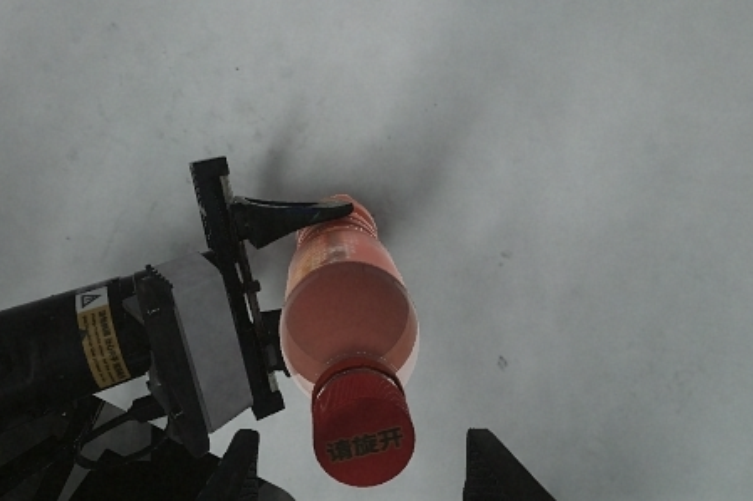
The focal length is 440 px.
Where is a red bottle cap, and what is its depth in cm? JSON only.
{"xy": [381, 441], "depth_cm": 12.7}
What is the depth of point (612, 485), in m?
0.34
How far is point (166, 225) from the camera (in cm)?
38.4
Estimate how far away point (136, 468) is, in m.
0.90
